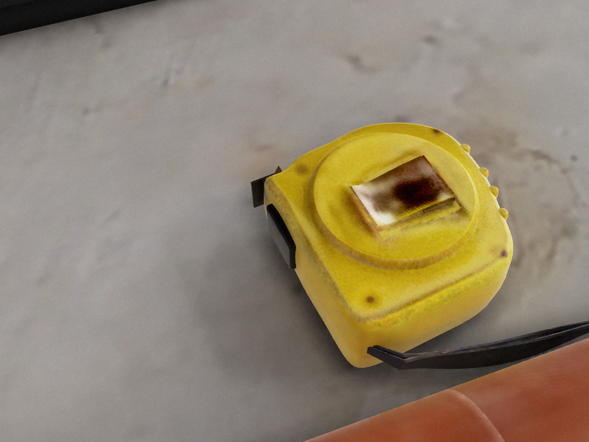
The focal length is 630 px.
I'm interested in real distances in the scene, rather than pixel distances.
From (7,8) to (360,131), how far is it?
203mm

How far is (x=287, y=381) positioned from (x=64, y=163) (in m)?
0.142

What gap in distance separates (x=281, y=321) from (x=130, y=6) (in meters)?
0.207

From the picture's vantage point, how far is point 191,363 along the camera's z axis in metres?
0.224

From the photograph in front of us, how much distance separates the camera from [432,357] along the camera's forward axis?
19.8cm

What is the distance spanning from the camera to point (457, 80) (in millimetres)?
306

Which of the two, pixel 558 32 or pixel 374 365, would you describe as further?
pixel 558 32

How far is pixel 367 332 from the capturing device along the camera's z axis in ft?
0.631

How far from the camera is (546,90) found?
0.987 ft

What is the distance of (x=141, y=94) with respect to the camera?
0.995 feet

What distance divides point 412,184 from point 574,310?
82 millimetres

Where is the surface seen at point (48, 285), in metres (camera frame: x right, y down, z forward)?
(-0.096, 0.025, 0.243)

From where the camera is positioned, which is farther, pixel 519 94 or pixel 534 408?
pixel 519 94

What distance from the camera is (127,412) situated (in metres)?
0.214

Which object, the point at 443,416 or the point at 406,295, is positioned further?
the point at 406,295

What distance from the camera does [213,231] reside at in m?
0.257

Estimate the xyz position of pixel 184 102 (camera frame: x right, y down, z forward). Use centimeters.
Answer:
(-5.3, -5.6, 30.0)

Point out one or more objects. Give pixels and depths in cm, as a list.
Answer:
- yellow tape measure [424, 209]: 20.8 cm
